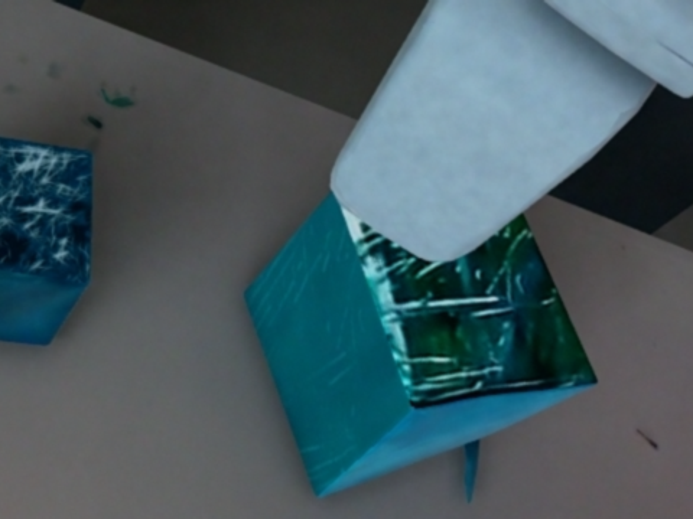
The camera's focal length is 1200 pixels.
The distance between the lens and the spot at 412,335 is 42.1 centimetres.
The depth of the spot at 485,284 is 44.9 centimetres.
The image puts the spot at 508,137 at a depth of 26.3 centimetres.
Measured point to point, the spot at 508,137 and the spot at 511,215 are 2.1 centimetres apart.
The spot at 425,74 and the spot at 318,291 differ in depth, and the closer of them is the spot at 425,74.
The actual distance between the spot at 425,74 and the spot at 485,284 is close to 19.8 centimetres.
